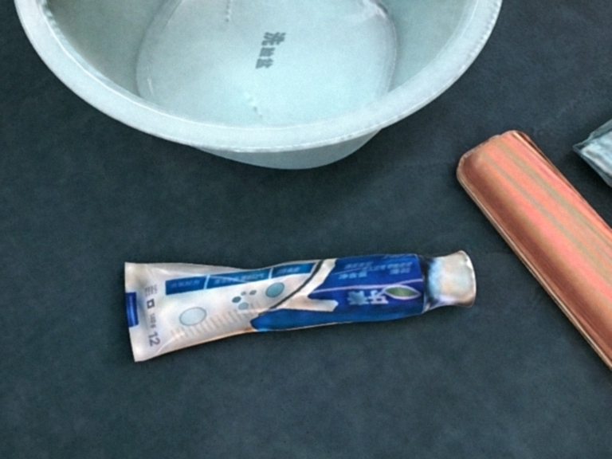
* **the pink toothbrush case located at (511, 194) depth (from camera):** 10.8in.
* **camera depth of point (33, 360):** 10.1in.
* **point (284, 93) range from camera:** 12.5in.
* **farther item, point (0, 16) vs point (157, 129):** Point (0, 16).
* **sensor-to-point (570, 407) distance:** 10.2in.
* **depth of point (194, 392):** 10.0in.
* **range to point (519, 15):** 14.0in.
